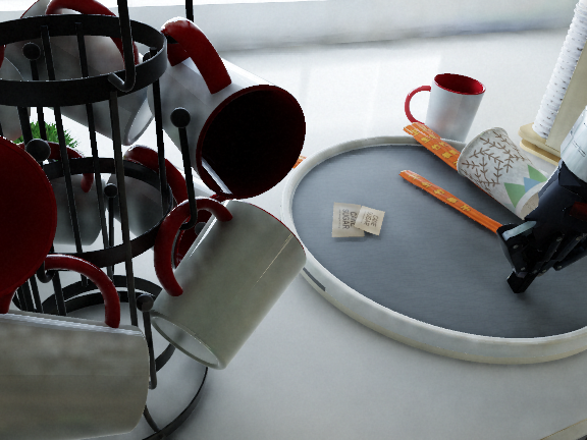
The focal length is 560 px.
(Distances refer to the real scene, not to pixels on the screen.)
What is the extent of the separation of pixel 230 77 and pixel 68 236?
241mm

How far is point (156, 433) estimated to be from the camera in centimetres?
47.2

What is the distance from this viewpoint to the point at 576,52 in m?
0.896

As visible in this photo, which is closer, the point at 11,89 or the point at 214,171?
the point at 11,89

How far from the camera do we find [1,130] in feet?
1.317

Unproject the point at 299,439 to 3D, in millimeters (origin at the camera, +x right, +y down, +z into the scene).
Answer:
(5, 195, 499)

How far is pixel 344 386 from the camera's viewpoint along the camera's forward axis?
0.551 meters

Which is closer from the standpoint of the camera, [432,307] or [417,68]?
[432,307]

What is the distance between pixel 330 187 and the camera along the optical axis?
2.647ft

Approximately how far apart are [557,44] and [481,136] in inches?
38.05

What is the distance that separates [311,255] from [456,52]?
3.219 feet

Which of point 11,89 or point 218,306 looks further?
point 218,306

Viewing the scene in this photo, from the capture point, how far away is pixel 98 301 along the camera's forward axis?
605mm

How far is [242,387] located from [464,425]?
0.211m

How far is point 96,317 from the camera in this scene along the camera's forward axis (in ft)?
1.941

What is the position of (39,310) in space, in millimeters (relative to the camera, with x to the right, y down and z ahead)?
(-229, 81, 502)

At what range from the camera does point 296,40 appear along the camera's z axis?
134.8 centimetres
